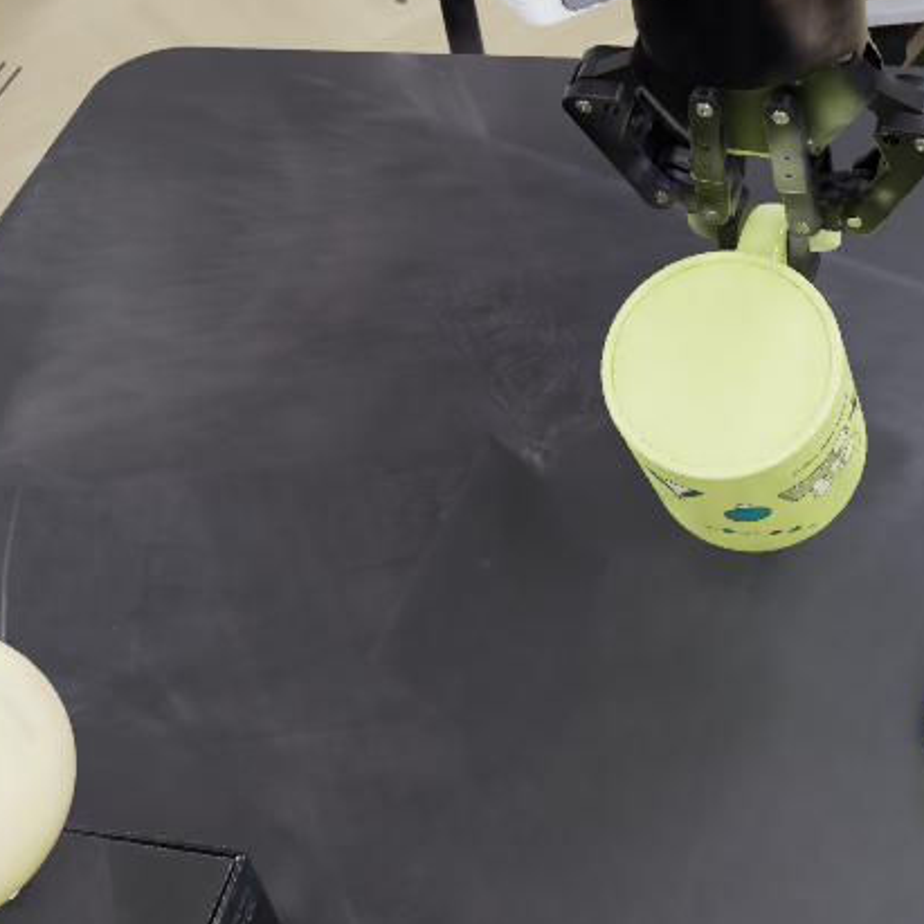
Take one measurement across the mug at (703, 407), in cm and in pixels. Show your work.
Actual span ≈ 8.0 cm
Edges: (626, 442), (842, 345)
Span in pixels = √((842 - 626)² + (442 - 345)²) = 237 px
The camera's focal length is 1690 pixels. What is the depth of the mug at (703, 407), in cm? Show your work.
Depth = focal length · actual span / span in pixels = 1690 · 8.0 / 237 = 57.0 cm
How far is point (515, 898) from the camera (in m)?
0.606
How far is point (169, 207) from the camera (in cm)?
93.2
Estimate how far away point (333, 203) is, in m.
0.920
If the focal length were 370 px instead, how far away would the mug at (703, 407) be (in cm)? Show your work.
Depth = focal length · actual span / span in pixels = 370 · 8.0 / 237 = 12.5 cm
